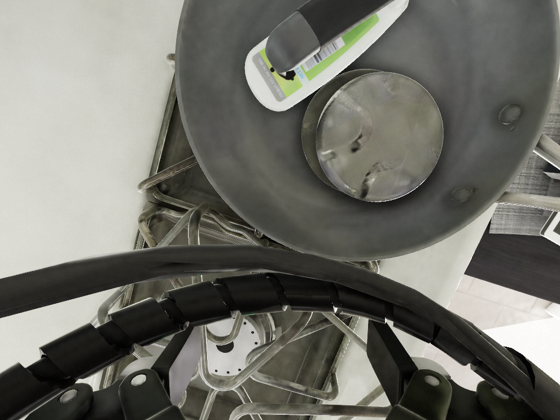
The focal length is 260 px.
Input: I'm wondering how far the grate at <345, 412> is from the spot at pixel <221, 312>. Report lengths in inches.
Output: 7.0
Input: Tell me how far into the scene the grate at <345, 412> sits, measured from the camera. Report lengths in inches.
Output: 7.4
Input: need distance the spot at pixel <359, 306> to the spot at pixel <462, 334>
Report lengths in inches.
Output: 1.1
